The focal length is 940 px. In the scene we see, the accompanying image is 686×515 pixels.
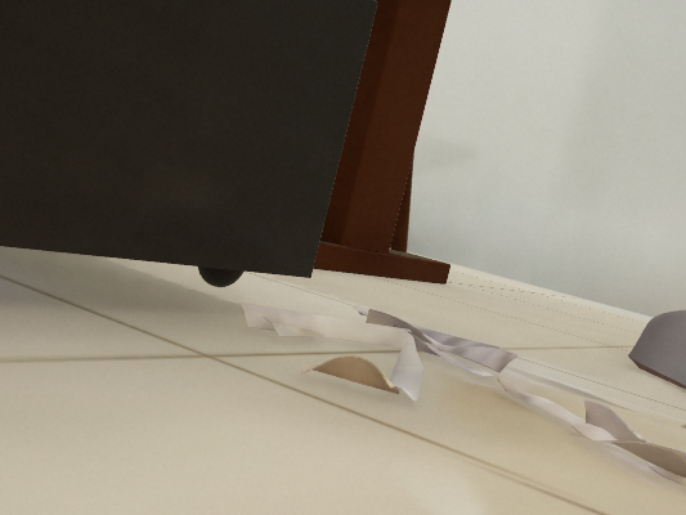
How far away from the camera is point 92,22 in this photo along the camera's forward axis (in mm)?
472

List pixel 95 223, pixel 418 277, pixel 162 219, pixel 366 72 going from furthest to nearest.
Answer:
pixel 418 277, pixel 366 72, pixel 162 219, pixel 95 223

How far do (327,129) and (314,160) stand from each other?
0.081ft

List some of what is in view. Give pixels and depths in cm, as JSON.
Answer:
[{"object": "white strips", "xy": [404, 372], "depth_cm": 61.2}]

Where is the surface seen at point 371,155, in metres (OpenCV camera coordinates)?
(0.044, -0.158, 1.456)

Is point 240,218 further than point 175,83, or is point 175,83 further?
point 240,218

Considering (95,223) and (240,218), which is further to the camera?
(240,218)

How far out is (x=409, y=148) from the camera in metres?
1.554

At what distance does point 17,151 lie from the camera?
1.486 ft

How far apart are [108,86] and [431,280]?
4.150ft

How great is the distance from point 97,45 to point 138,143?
6.2 centimetres

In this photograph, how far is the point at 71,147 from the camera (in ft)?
1.575

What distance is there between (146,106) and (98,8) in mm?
62

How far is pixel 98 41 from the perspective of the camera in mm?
479

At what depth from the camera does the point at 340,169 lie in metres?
1.454

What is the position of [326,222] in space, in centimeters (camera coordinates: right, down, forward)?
(-2.6, -5.5, 146.0)

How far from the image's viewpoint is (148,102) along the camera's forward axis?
518 millimetres

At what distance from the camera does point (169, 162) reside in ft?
1.780
